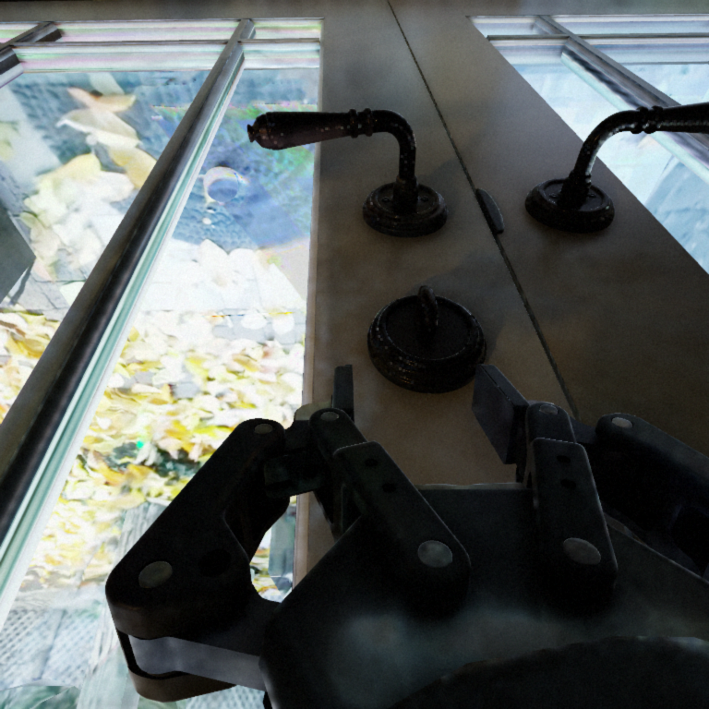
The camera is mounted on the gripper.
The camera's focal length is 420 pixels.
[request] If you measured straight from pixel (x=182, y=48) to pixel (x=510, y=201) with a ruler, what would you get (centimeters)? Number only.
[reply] 63.0
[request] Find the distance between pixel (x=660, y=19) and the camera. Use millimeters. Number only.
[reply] 796
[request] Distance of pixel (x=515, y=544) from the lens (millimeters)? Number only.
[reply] 82
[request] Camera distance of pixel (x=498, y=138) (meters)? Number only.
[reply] 0.424
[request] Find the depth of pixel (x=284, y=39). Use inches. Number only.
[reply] 26.7
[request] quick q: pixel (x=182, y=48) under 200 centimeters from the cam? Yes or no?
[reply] yes
